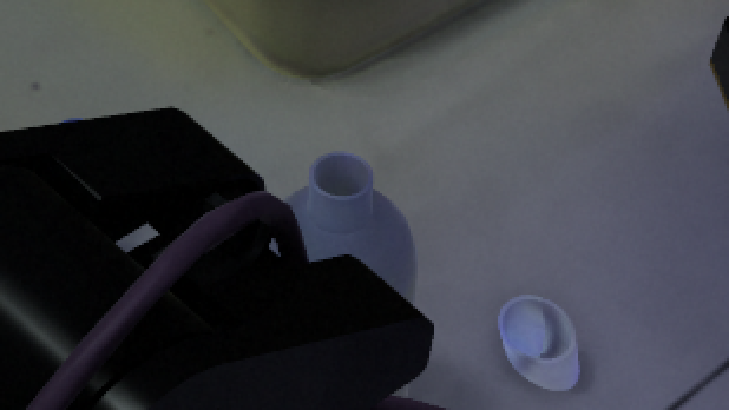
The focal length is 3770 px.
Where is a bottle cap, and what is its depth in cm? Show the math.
Pixel: (546, 335)
Opposite edges: (532, 294), (545, 388)
Apparent span = sqrt((545 - 532)^2 + (388 - 294)^2) = 95 px
Real span ≈ 3.3 cm
Depth = focal length * real span / apparent span = 3770 * 3.3 / 95 = 131.0 cm
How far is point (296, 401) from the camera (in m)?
0.898
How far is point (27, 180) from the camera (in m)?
0.890
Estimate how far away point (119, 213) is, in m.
0.949
